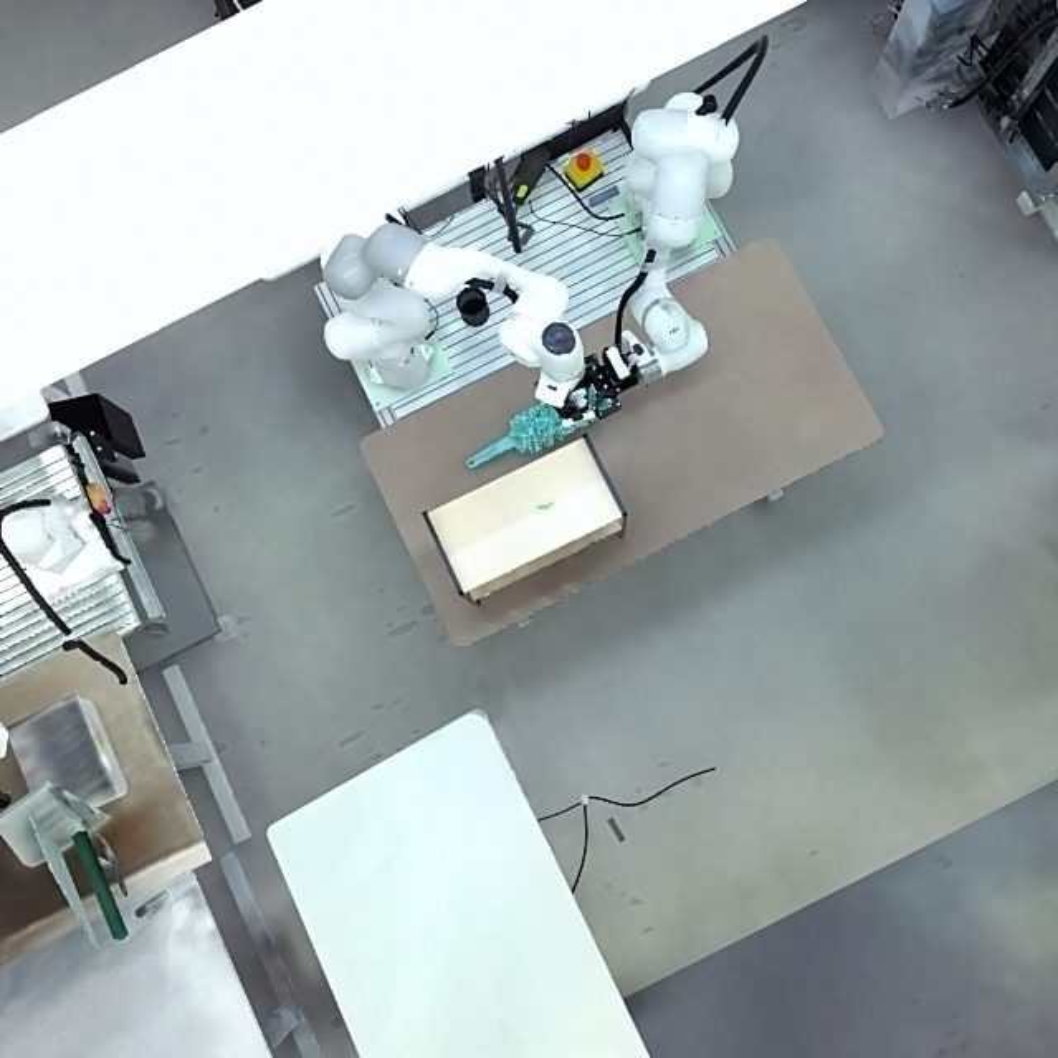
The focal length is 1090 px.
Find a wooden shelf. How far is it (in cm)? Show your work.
Pixel: (495, 541)
Opposite edges: (444, 562), (611, 482)
Size in pixels = √((611 − 444)² + (562 − 482)²) = 185 px
Real size ≈ 40.9 cm
Depth = focal length × real size ÷ size in pixels = 1090 × 40.9 ÷ 185 = 241.0 cm
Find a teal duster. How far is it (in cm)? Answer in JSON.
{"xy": [523, 437], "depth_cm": 272.7}
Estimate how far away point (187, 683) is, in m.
3.634
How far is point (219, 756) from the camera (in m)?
3.591
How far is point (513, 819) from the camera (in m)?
2.670
